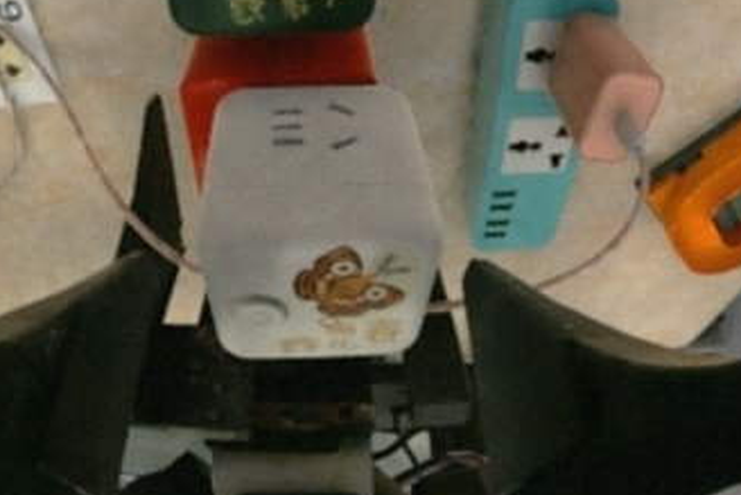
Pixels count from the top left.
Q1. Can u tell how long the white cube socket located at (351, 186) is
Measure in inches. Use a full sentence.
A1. Based on the photo, the length of the white cube socket located at (351, 186) is estimated at 3.0 in.

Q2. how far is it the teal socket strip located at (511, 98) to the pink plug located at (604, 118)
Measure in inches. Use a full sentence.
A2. Measured point to point, the teal socket strip located at (511, 98) and the pink plug located at (604, 118) are 2.1 in apart.

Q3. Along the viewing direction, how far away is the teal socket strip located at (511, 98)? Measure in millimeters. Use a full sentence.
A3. The distance from the camera to the teal socket strip located at (511, 98) is 227 mm.

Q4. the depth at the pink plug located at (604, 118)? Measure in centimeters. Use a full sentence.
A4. The distance between the lens and the pink plug located at (604, 118) is 17.9 cm.

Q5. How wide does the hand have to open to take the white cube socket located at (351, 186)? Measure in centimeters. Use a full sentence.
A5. The span of the white cube socket located at (351, 186) from edge to edge is 5.4 cm.

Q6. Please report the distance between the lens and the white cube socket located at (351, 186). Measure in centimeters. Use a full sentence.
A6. From the lens, the white cube socket located at (351, 186) is about 12.7 cm away.

